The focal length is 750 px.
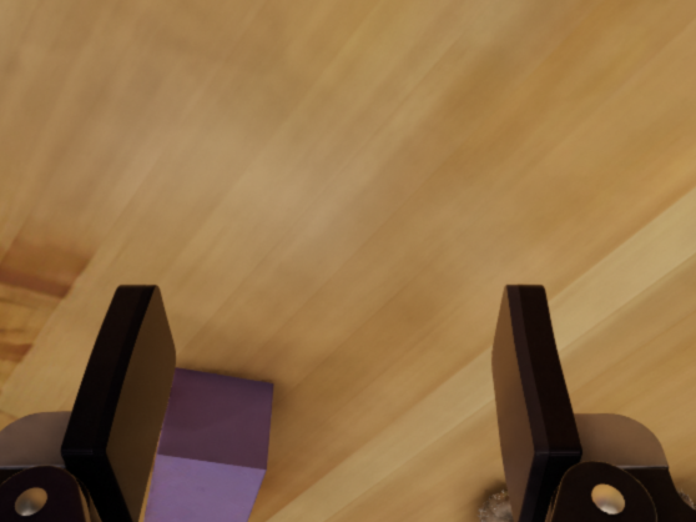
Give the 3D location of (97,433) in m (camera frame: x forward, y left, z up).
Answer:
(0.106, 0.035, -0.024)

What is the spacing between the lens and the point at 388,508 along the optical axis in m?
0.342

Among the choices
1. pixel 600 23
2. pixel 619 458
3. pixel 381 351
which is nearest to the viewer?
pixel 619 458

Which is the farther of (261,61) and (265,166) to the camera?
(265,166)

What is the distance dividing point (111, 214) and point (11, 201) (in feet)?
0.094

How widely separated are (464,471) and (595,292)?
0.112 meters

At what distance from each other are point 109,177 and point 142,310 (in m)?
0.104

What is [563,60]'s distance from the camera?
0.193 meters

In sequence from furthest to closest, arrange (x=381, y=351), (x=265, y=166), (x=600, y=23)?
(x=381, y=351), (x=265, y=166), (x=600, y=23)

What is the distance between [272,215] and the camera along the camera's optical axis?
227 millimetres

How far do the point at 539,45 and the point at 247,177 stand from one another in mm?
88

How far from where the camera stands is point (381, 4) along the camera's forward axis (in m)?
0.183

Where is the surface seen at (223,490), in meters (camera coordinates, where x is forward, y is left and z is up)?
(0.260, 0.043, -0.079)

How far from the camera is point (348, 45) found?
190 mm

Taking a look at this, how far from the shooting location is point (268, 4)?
183mm

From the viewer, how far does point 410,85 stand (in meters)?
0.198

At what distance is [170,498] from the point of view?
26.3 centimetres

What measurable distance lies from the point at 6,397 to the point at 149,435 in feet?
0.616

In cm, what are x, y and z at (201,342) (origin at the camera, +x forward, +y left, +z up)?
(26.5, 5.2, -2.9)

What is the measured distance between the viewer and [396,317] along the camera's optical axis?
0.844ft

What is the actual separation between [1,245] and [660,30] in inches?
7.82

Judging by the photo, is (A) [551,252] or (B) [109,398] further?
(A) [551,252]

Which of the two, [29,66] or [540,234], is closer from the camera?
[29,66]
